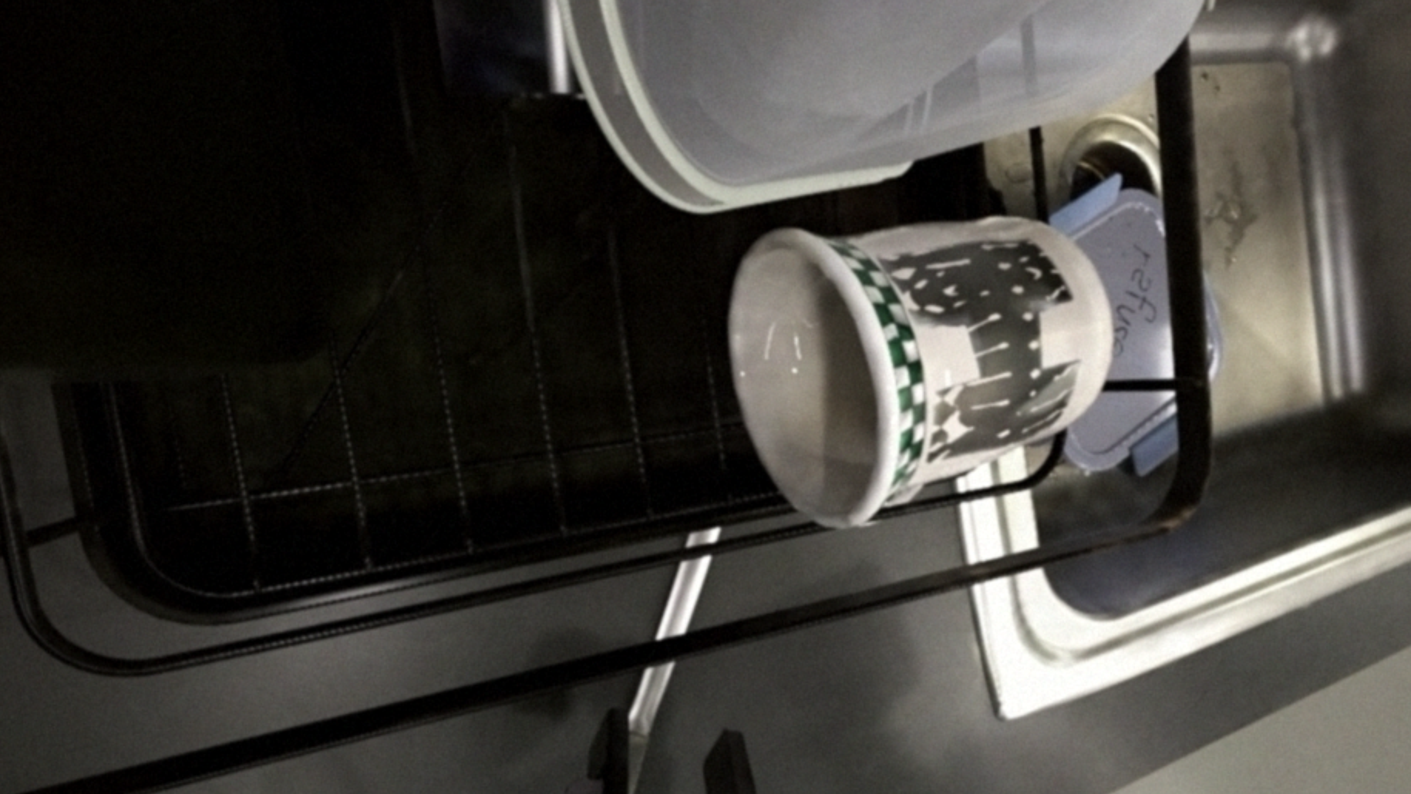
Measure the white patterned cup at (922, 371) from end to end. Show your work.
True size ~ 11.2 cm
Endpoints: (734, 382), (1111, 362)
Size in the image = sqrt((1111 - 734)**2 + (382 - 362)**2) = 378 px
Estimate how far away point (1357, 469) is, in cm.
50.8
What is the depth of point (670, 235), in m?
0.252
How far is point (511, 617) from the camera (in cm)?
25.2
